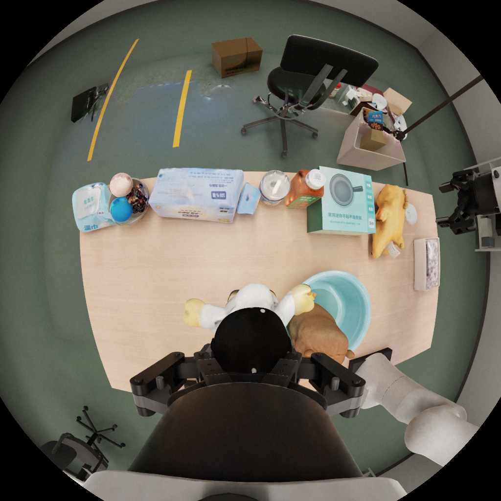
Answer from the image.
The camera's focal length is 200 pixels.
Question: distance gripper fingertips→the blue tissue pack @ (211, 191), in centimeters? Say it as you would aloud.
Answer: thirty-one centimetres

